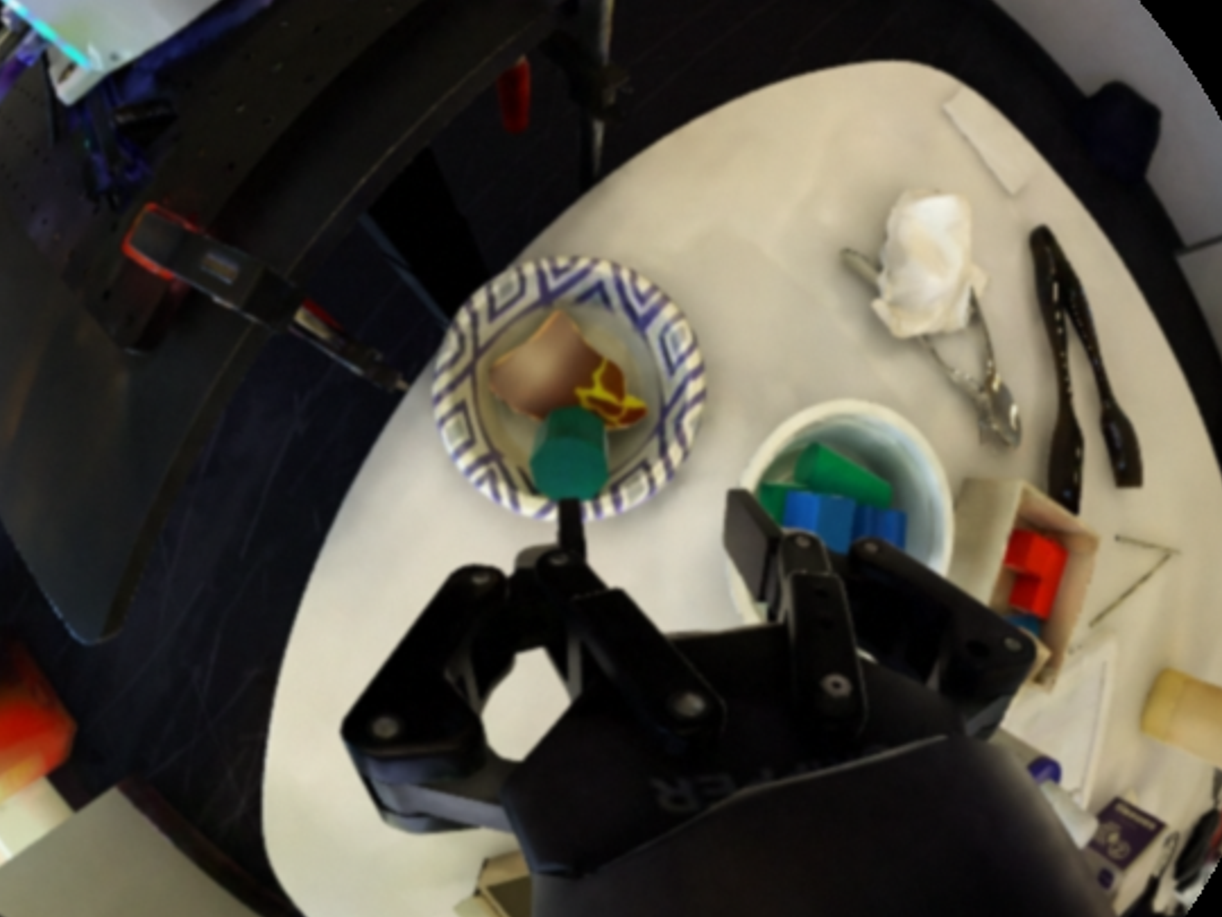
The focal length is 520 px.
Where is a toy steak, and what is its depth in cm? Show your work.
Pixel: (551, 349)
Opposite edges: (537, 421), (603, 357)
Size in pixels = √((603 - 537)² + (421 - 357)²) = 92 px
True size ≈ 5.4 cm
Depth = focal length × true size / size in pixels = 520 × 5.4 / 92 = 30.5 cm
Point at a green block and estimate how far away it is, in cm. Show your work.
Pixel: (553, 465)
Opposite edges: (532, 453), (608, 453)
Size in pixels = 608 - 532 = 76 px
True size ≈ 3.8 cm
Depth = focal length × true size / size in pixels = 520 × 3.8 / 76 = 26.0 cm
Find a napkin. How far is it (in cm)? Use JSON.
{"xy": [942, 234], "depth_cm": 26.7}
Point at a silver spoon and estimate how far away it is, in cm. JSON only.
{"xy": [1003, 417], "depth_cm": 30.6}
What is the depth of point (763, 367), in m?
0.314
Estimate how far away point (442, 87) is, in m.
0.167
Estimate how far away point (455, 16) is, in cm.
16.6
